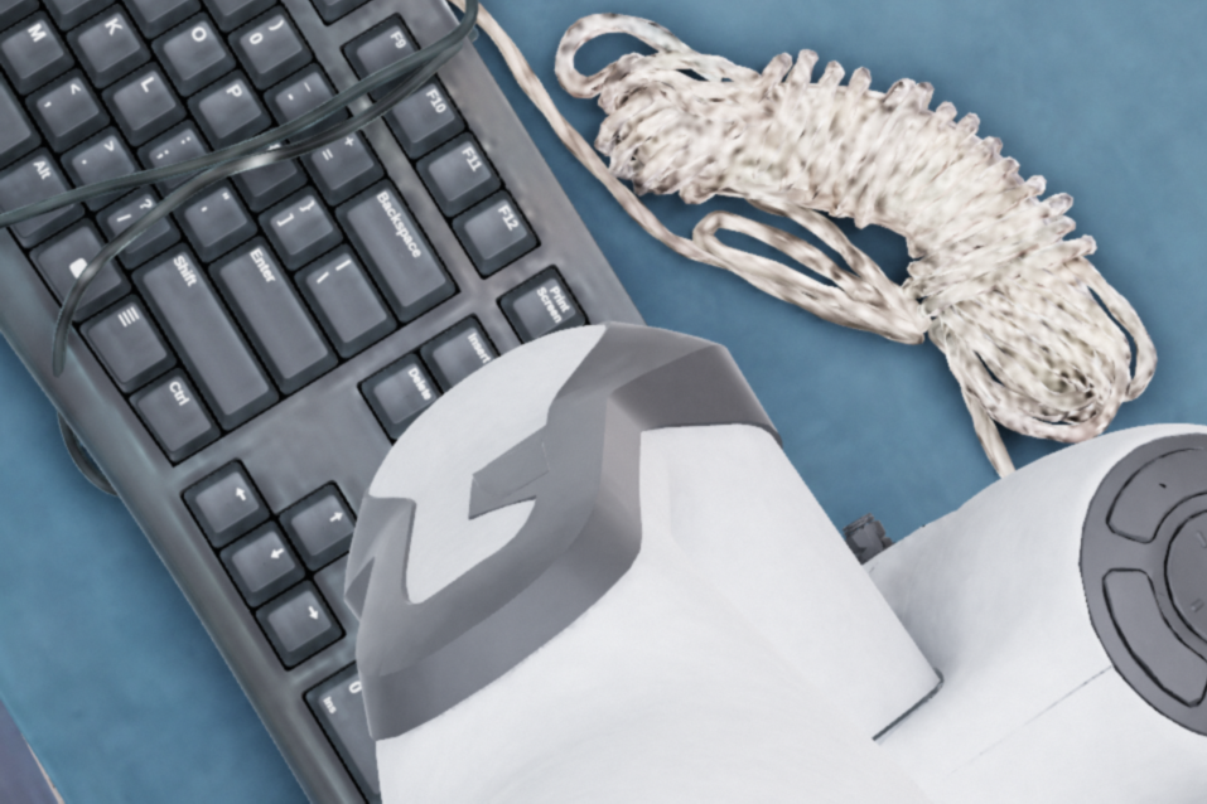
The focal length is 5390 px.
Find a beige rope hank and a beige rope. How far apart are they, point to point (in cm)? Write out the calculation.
Beige rope hank: pixel (1013, 284), depth ≈ 147.9 cm
Beige rope: pixel (777, 280), depth ≈ 150.4 cm
Gap across the image ≈ 6.5 cm
Depth gap = 150.4 - 147.9 = 2.5 cm
Straight-line distance = sqrt(gap across the image^2 + depth gap^2) = sqrt(6.5^2 + 2.5^2) = 7.0 cm
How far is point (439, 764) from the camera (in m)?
0.972
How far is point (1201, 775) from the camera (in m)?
1.144
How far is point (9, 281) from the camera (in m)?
1.477
